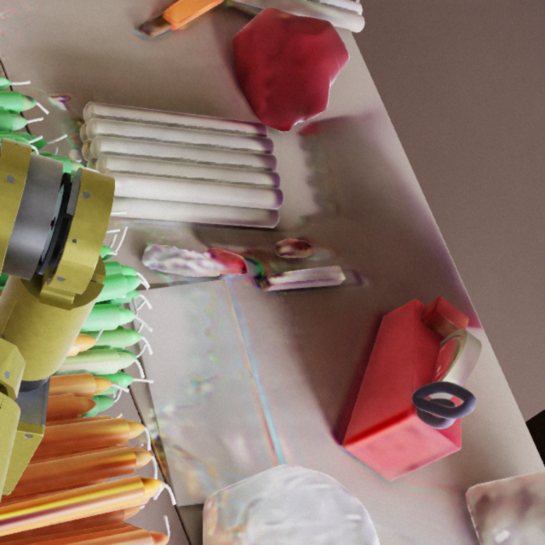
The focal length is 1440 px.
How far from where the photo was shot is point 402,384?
150.5 centimetres

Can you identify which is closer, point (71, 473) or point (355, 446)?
point (71, 473)

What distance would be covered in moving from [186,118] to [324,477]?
0.441 m

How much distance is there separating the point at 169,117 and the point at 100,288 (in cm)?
81.2

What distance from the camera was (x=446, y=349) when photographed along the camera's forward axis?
5.057ft

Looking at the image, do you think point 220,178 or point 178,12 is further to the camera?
point 178,12

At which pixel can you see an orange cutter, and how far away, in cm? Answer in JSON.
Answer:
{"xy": [193, 7], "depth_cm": 172.4}

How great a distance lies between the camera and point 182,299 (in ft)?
4.869

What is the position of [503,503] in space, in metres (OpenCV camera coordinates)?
(0.244, 0.244, 1.520)

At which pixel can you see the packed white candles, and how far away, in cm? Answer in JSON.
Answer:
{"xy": [148, 173], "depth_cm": 150.0}

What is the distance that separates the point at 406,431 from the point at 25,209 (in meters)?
0.843

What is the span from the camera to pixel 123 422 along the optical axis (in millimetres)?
1255

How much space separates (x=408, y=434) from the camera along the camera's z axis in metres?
1.475

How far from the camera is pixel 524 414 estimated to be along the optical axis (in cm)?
286.3

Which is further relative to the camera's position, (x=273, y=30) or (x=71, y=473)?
(x=273, y=30)

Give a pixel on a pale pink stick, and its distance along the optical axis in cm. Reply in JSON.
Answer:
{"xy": [323, 279], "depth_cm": 160.0}

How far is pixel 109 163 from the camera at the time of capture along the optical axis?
147.2cm

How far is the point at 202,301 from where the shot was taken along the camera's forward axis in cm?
149.7

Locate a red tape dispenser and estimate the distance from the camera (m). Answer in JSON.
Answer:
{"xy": [377, 435], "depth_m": 1.484}

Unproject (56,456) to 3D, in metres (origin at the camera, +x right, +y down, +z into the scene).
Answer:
(-0.184, 0.156, 1.225)

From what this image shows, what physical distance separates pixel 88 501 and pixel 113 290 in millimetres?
227
